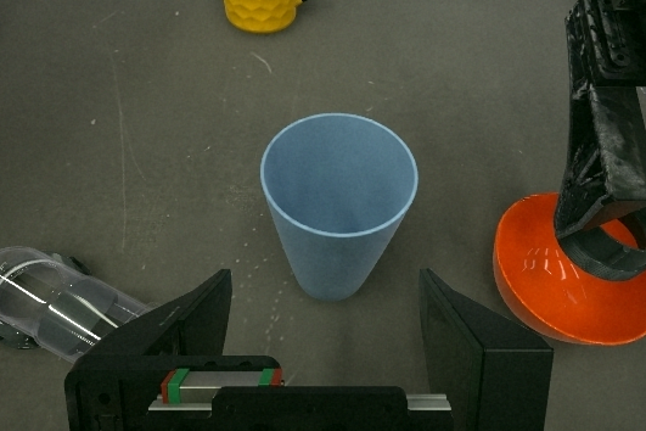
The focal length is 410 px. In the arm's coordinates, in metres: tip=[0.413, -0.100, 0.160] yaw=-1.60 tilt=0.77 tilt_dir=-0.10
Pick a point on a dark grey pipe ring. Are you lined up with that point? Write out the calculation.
Dark grey pipe ring: at (594, 253)
Where the gripper would land, going straight down: (321, 355)
Gap right in the picture ≈ 0.150 m
Gap up in the picture ≈ 0.034 m
Picture right, in the arm's axes = (cos(yaw), sin(yaw)) = (cos(-1.60), sin(-1.60)) = (-0.029, -1.000)
Picture up, in the arm's axes = (-sin(yaw), cos(yaw)) = (1.000, -0.029)
Move = gap right × picture right + gap up × picture up = 0.150 × (-0.029, -1.000) + 0.034 × (1.000, -0.029) = (0.030, -0.151) m
Target = tip + move = (0.413, -0.100) + (0.030, -0.151) = (0.443, -0.251) m
Length of the move = √(0.030² + (-0.151)²) = 0.154 m
Lined up (within 0.02 m)? 0.154 ≥ 0.02, so no
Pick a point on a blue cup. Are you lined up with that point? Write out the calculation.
Blue cup: at (346, 172)
Where the gripper would land, going straight down: (321, 355)
Gap right in the picture ≈ 0.011 m
Gap up in the picture ≈ 0.104 m
Picture right, in the arm's axes = (cos(yaw), sin(yaw)) = (cos(-1.60), sin(-1.60)) = (-0.029, -1.000)
Picture up, in the arm's axes = (-sin(yaw), cos(yaw)) = (1.000, -0.029)
Move = gap right × picture right + gap up × picture up = 0.011 × (-0.029, -1.000) + 0.104 × (1.000, -0.029) = (0.104, -0.014) m
Target = tip + move = (0.413, -0.100) + (0.104, -0.014) = (0.517, -0.114) m
Length of the move = √(0.104² + (-0.014)²) = 0.105 m
Lined up (within 0.02 m)? 0.105 ≥ 0.02, so no
